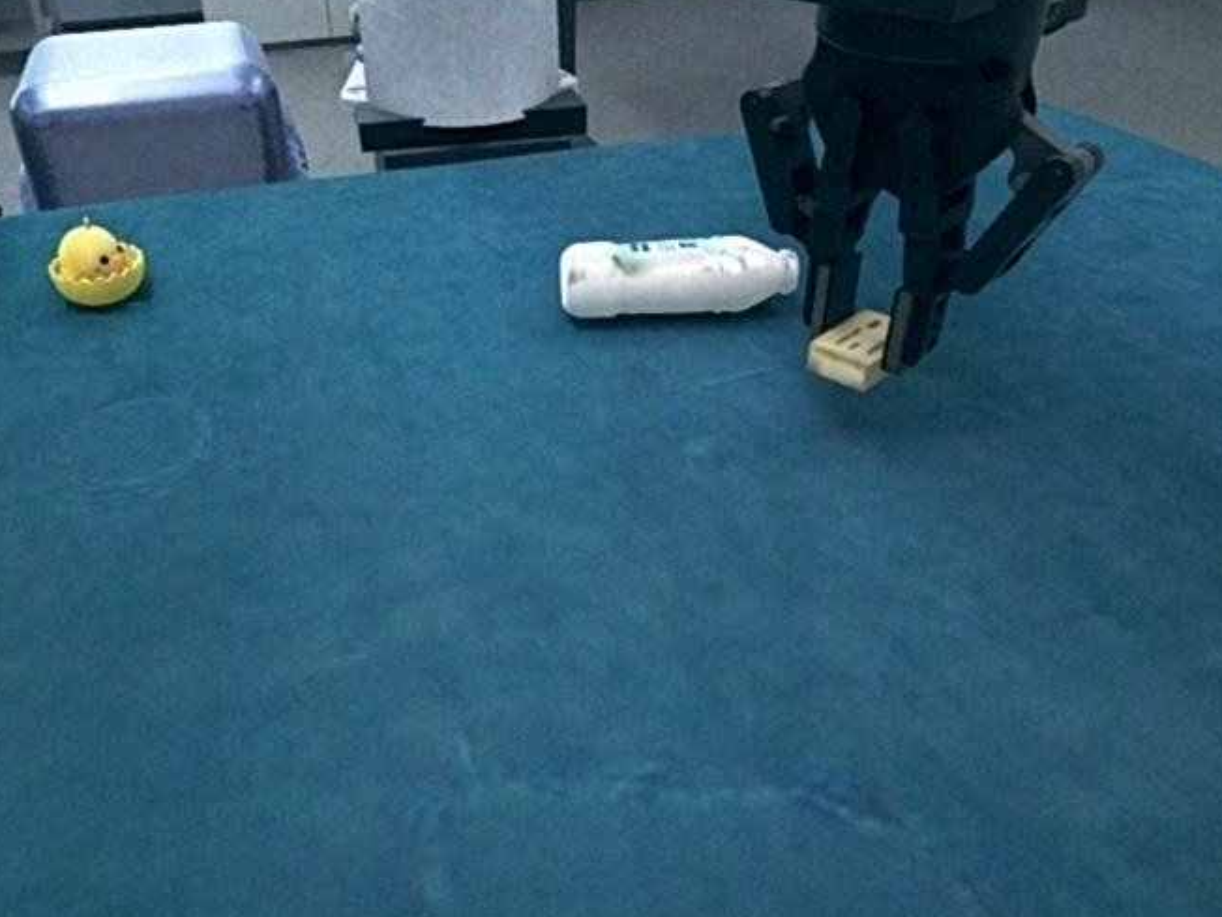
In the depth comparison of the cream eraser block and the yellow round shell, the closer one is the cream eraser block.
To fit around the white bottle at (750, 274), the fingers should spread 1.4 inches.
Seen from the camera, the small yellow toy lies at a depth of 20.5 inches.
The object referred to as the white bottle at (750, 274) is roughly 4.7 inches long.
